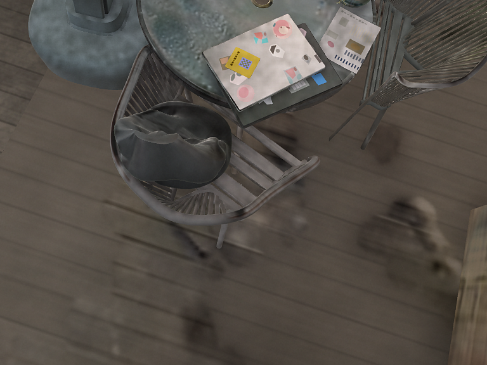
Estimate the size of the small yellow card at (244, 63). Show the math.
Real span ≈ 8.4 cm
Opposite edges: (230, 56), (255, 69)
Span in pixels = √((255 − 230)² + (69 − 56)²) = 28 px
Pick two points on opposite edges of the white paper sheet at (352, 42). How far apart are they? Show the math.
Real span ≈ 15.3 cm
Opposite edges: (327, 29), (368, 51)
Span in pixels = √((368 − 327)² + (51 − 29)²) = 47 px
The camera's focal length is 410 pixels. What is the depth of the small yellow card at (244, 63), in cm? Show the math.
Depth = focal length × real span / span in pixels = 410 × 8.4 / 28 = 123.0 cm
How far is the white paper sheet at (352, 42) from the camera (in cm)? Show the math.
Depth = focal length × real span / span in pixels = 410 × 15.3 / 47 = 133.5 cm
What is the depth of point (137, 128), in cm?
101.6
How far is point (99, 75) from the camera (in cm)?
176.6
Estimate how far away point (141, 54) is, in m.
1.25
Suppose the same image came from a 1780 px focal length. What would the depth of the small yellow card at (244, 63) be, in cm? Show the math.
Depth = focal length × real span / span in pixels = 1780 × 8.4 / 28 = 534.0 cm
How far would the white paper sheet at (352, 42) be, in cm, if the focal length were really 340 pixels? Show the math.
Depth = focal length × real span / span in pixels = 340 × 15.3 / 47 = 110.7 cm
